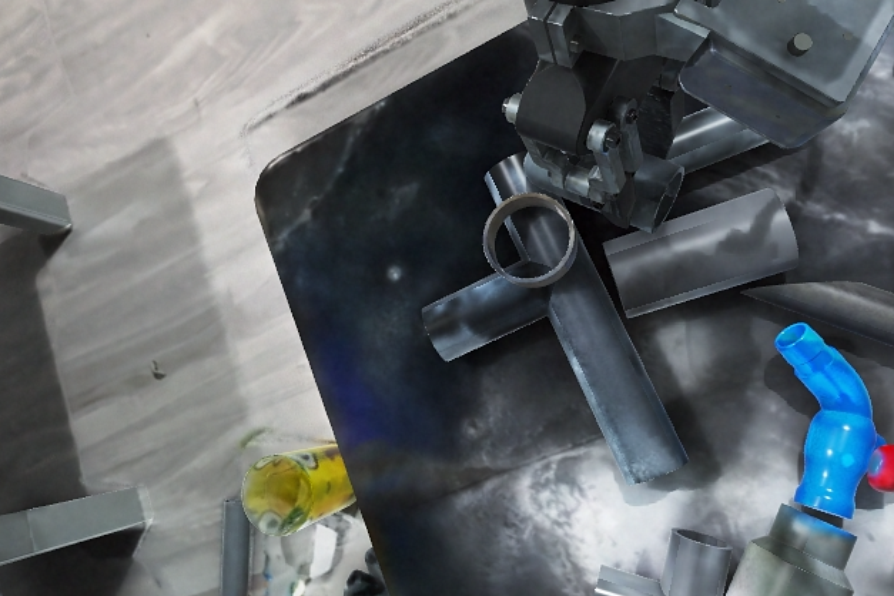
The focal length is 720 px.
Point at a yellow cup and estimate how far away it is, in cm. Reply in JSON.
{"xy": [311, 479], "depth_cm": 58.8}
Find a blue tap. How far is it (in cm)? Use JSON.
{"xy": [833, 475], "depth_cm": 32.0}
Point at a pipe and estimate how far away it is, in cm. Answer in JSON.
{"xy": [871, 320], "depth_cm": 32.3}
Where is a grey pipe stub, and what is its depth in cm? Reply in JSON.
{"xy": [747, 234], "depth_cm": 32.7}
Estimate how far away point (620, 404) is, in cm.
34.3
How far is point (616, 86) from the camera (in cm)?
23.5
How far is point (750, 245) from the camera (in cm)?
32.7
